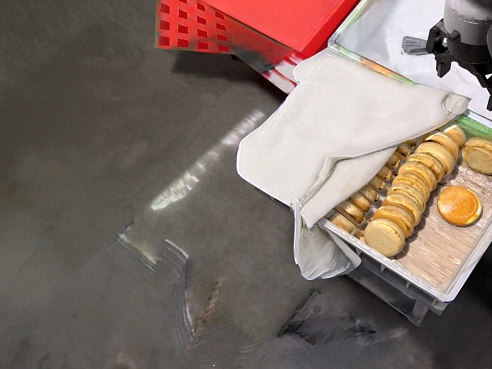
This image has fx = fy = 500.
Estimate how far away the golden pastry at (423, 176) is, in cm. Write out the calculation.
Actual span ≈ 9.1 cm
Opposite edges: (401, 165), (436, 183)
Span in pixels = sqrt((436 - 401)^2 + (183 - 165)^2) = 39 px
Distance = focal length * actual span / span in pixels = 500 * 9.1 / 39 = 116.7 cm
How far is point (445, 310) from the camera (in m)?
1.888
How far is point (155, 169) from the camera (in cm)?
241.0
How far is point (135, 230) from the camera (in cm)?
232.6
